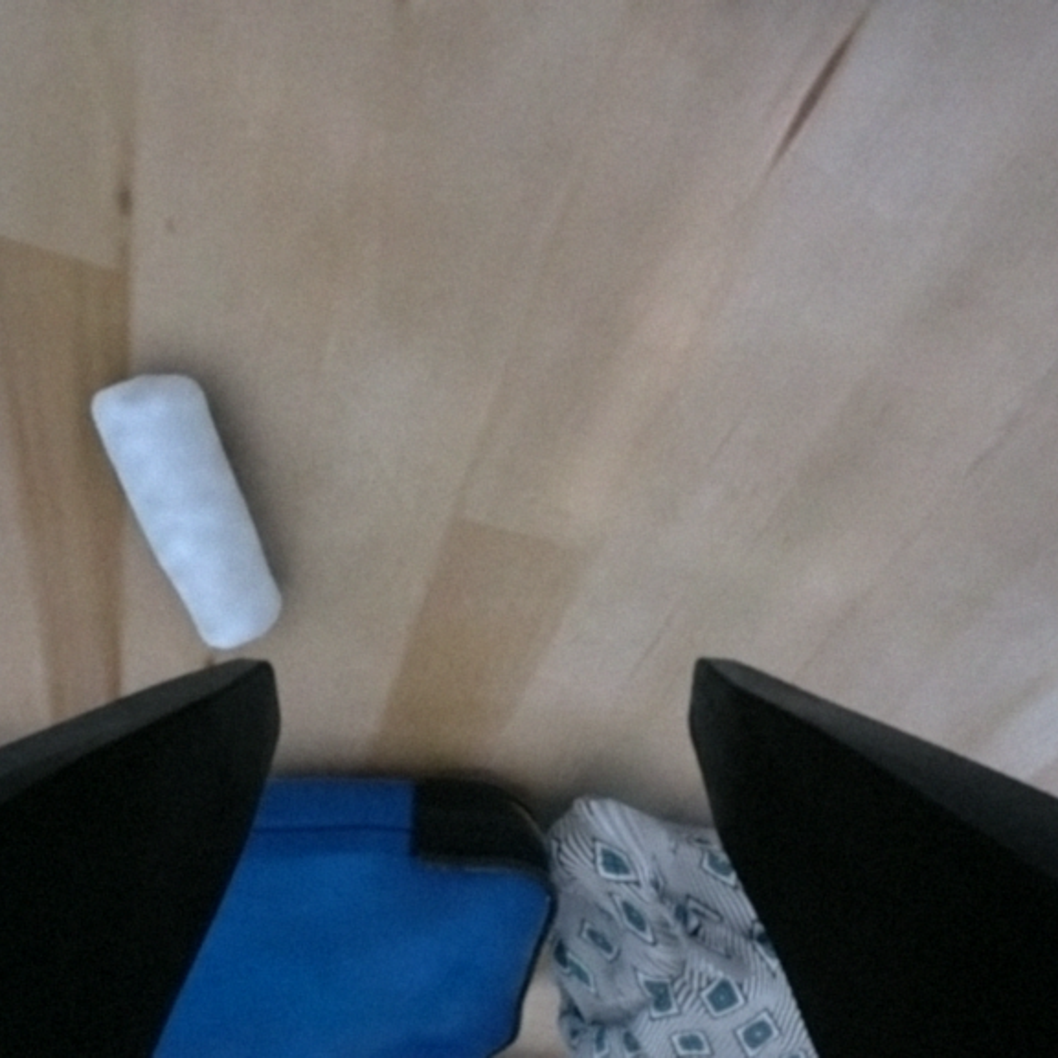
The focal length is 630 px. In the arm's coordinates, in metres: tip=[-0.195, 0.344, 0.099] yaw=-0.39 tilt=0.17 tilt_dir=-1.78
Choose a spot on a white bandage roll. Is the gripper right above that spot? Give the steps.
White bandage roll: pixel (206, 500)
Where the gripper would land: (470, 368)
Offset right in the image ≈ -0.066 m
Offset up in the image ≈ -0.025 m
Image right, in the arm's axes = (cos(yaw), sin(yaw)) = (cos(-0.39), sin(-0.39)) = (0.925, -0.380)
Image up, in the arm's axes = (-sin(yaw), cos(yaw)) = (0.380, 0.925)
Move = offset right * image right + offset up * image up = -0.066 * (0.925, -0.380) + (-0.025) * (0.380, 0.925) = (-0.071, 0.002) m
New position = tip + move = (-0.195, 0.344) + (-0.071, 0.002) = (-0.266, 0.346) m
Distance to move = sqrt((-0.071)^2 + 0.002^2) = 0.071 m
Lined up (within 0.02 m)? 0.071 >= 0.02, so no
